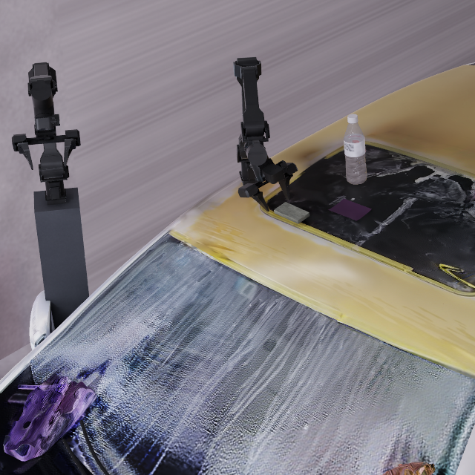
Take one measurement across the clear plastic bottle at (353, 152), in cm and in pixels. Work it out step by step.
True span ≈ 6.6 cm
Edges: (344, 153), (365, 152)
Span in pixels = √((365 - 344)² + (153 - 152)²) = 21 px
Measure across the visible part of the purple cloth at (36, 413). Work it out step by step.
True span ≈ 27.4 cm
Edges: (4, 450), (69, 378)
Span in pixels = √((69 - 4)² + (450 - 378)²) = 97 px
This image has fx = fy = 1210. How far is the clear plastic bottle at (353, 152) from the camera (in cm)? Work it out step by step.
Distance = focal length × true span / span in pixels = 1210 × 6.6 / 21 = 380.3 cm
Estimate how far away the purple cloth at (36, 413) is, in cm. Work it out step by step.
Distance = focal length × true span / span in pixels = 1210 × 27.4 / 97 = 341.8 cm
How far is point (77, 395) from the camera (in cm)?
346.0
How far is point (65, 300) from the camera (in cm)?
392.8
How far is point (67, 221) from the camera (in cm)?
378.7
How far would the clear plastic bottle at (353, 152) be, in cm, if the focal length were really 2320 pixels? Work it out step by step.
Distance = focal length × true span / span in pixels = 2320 × 6.6 / 21 = 729.1 cm
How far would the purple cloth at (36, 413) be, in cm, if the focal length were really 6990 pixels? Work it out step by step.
Distance = focal length × true span / span in pixels = 6990 × 27.4 / 97 = 1974.5 cm
